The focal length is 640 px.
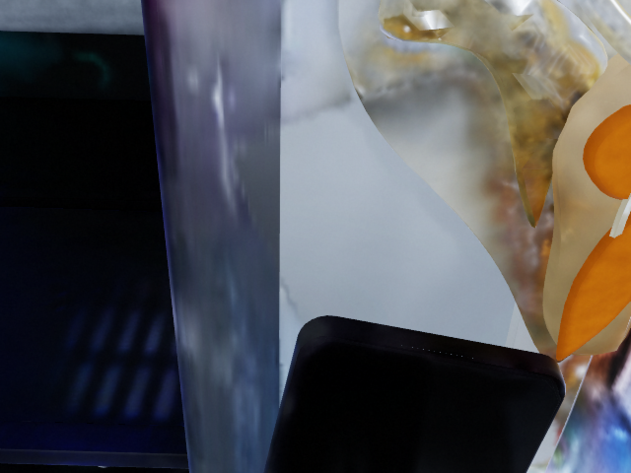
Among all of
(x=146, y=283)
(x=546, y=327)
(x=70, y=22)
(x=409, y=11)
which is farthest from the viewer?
(x=70, y=22)

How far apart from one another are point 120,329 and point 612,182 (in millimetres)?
390

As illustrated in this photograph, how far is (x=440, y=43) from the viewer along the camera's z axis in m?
0.167

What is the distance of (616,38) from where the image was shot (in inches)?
5.59

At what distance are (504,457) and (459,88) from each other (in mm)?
102

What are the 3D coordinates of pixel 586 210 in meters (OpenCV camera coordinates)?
(0.075, -0.007, 0.177)

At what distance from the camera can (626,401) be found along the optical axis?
0.206 metres

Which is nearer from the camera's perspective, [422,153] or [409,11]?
[409,11]

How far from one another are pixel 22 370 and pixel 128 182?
0.287m

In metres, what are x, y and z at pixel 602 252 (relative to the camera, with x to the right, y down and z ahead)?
(0.079, 0.004, 0.176)

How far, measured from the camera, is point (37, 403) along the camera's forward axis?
16.02 inches

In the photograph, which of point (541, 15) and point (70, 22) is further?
point (70, 22)

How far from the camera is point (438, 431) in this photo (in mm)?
171

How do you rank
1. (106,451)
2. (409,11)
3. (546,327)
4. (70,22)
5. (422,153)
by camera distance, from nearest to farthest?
1. (409,11)
2. (422,153)
3. (546,327)
4. (106,451)
5. (70,22)

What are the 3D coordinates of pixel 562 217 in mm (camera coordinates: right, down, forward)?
(71, -6, 184)

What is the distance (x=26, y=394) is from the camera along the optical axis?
41.3cm

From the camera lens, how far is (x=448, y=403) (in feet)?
0.547

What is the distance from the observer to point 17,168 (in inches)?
27.63

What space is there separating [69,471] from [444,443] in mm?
491

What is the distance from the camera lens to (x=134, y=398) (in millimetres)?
415

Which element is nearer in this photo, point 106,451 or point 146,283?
point 106,451

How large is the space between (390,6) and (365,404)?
101 mm

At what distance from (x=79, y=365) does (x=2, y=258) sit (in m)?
0.167
